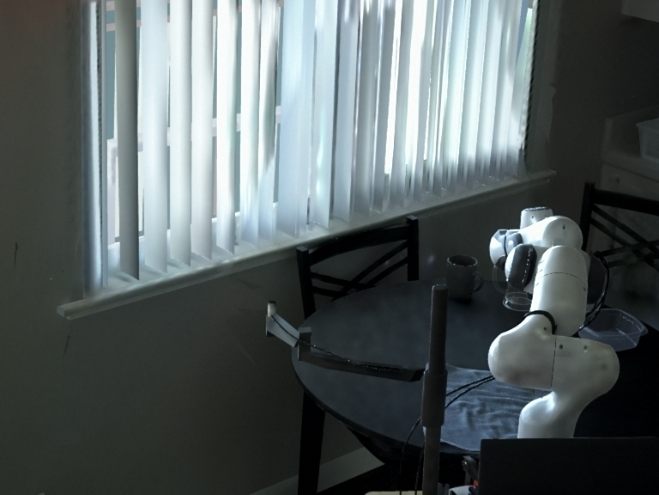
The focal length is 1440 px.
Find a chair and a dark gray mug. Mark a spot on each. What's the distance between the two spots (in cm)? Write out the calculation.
Chair: pixel (316, 256), depth ≈ 411.1 cm
Dark gray mug: pixel (462, 290), depth ≈ 408.5 cm
Difference in the image plane ≈ 42.5 cm
Depth difference = 411.1 − 408.5 = 2.6 cm
Distance = √(difference in the image plane² + depth difference²) = √(42.5² + 2.6²) = 42.6 cm
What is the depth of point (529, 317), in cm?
289.3
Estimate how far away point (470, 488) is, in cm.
304.9
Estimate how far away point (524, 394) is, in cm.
356.6
